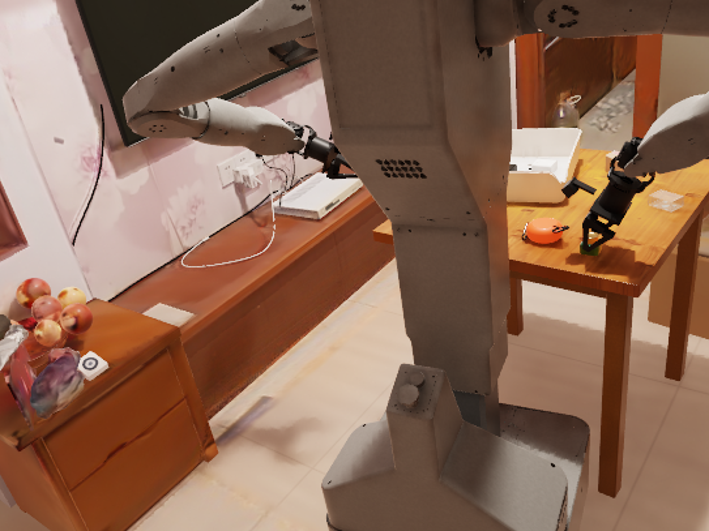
What is the Euclidean distance between the clear plastic box at pixel x=660, y=200 and the orange round case at pixel x=549, y=231?
0.30 m.

camera distance: point x=300, y=42 less than the clear plastic box at pixel x=660, y=200? (yes/no)
Yes.

Work out how far point x=623, y=282 is from point x=499, y=265.
0.27 m.

Is point x=499, y=265 set back farther from the camera than the orange round case at pixel x=549, y=231? (yes/no)
No.

Depth ordering question: point x=623, y=282 in front of point x=425, y=0 relative to the camera? (yes/no)
No.

How far does the camera sit from point x=458, y=449?
1.31 m.

